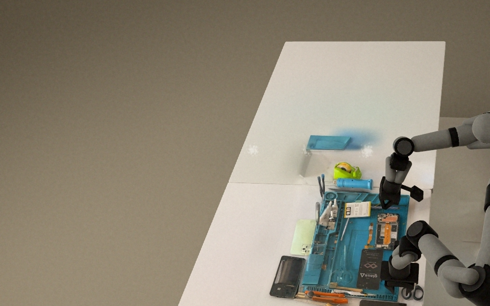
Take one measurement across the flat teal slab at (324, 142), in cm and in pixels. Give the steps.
Real size ≈ 15.7 cm
Opposite edges: (308, 142), (347, 142)
Apparent size = 347 - 308 = 39 px
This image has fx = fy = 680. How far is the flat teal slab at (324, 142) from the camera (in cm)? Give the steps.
Depth = focal length * real size / apparent size = 680 * 15.7 / 39 = 273.7 cm
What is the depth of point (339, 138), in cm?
269.5
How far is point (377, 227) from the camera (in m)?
2.314
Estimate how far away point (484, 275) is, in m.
1.463
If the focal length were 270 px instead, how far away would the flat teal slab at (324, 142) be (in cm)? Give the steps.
Depth = focal length * real size / apparent size = 270 * 15.7 / 39 = 108.7 cm
